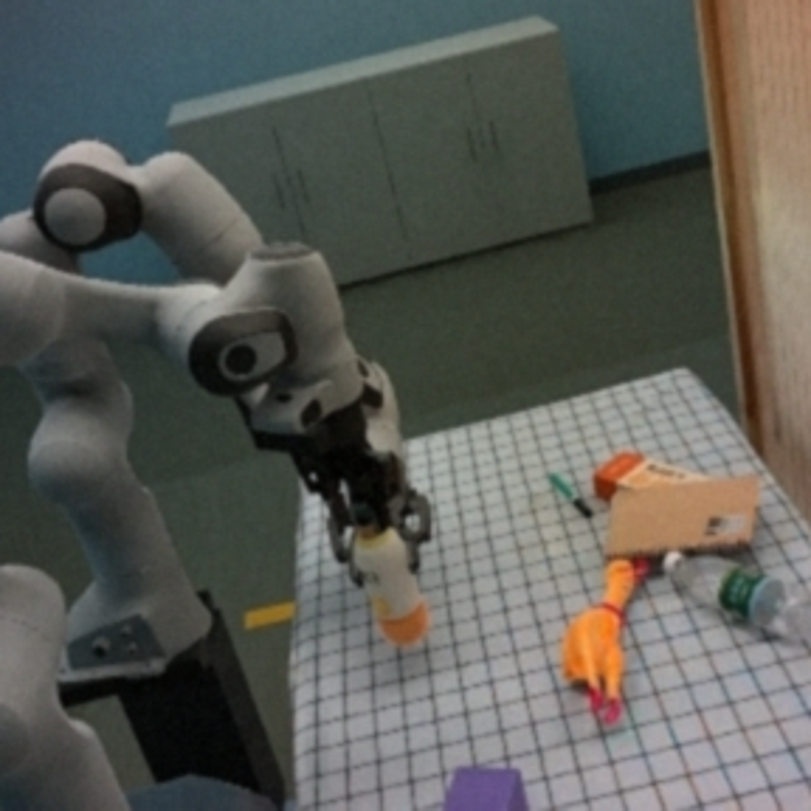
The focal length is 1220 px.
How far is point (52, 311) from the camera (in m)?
1.143
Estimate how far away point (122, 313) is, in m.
1.273
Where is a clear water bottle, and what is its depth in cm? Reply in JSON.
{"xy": [770, 612], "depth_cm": 148.0}
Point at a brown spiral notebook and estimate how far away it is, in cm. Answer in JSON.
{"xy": [691, 530], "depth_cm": 166.3}
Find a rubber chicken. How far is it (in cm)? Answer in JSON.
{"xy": [589, 654], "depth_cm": 146.4}
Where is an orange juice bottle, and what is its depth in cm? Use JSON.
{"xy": [387, 598], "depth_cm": 152.3}
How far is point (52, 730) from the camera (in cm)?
112.1
